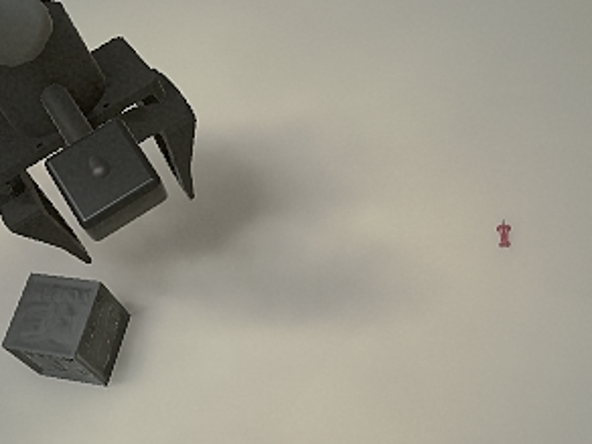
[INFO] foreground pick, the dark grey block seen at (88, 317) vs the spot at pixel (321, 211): the dark grey block seen at (88, 317)
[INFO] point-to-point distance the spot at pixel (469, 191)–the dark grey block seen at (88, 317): 26.7 centimeters
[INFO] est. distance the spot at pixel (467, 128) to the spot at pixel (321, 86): 11.9 centimeters
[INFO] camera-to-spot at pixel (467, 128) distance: 55.8 centimeters
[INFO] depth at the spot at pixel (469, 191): 53.1 centimeters
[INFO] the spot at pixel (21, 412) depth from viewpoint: 50.5 centimeters
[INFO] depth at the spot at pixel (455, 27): 60.8 centimeters
